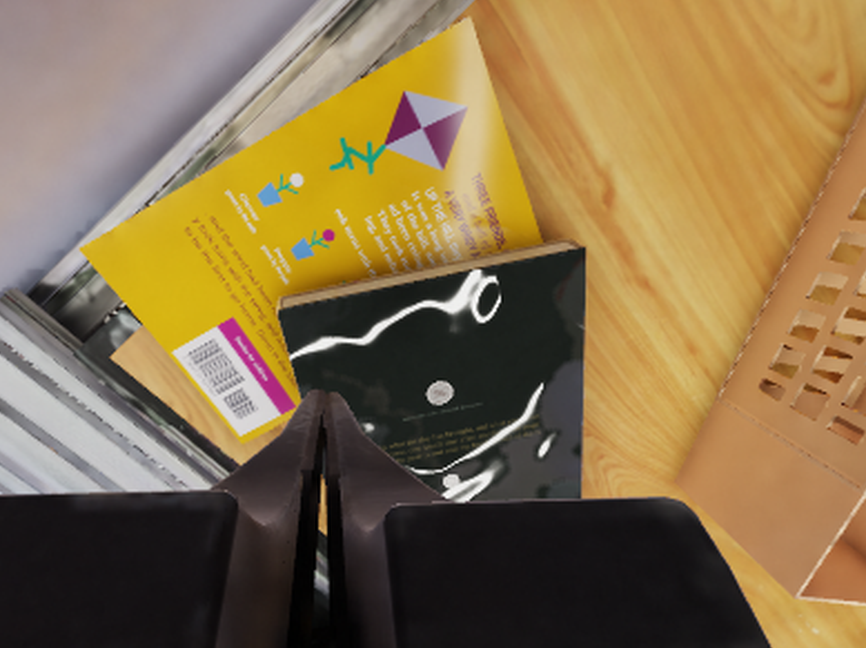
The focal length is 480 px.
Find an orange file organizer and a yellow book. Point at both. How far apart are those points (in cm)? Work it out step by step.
Orange file organizer: pixel (769, 466), depth ~ 25.7 cm
Yellow book: pixel (188, 257), depth ~ 22.8 cm
Difference across the image ~ 31.9 cm
Depth difference = 25.7 - 22.8 = 2.9 cm
Total distance = sqrt(difference across the image**2 + depth difference**2) = sqrt(31.9**2 + 2.9**2) = 32.0 cm
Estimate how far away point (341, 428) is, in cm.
10.6
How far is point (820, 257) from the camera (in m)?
0.248
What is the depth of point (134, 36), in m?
0.148
